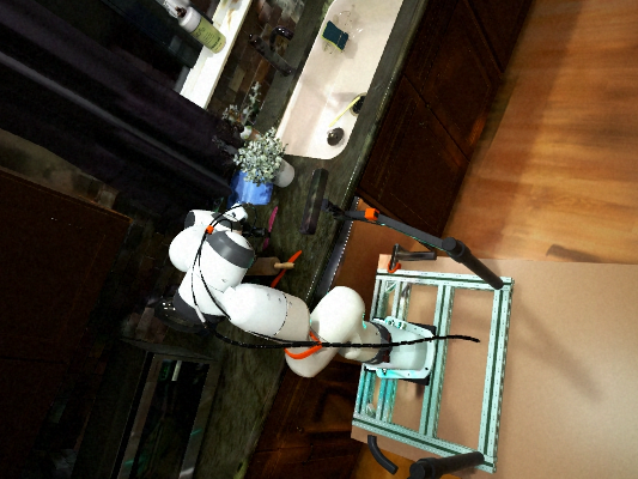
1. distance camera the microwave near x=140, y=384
4.4 feet
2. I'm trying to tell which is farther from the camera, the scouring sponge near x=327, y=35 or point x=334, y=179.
the scouring sponge near x=327, y=35
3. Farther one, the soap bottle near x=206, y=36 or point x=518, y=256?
point x=518, y=256
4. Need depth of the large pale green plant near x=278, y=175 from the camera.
5.2 feet
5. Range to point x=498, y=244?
6.8 feet
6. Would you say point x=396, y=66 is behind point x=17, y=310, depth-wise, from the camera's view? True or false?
true
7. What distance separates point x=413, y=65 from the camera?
5.2 feet
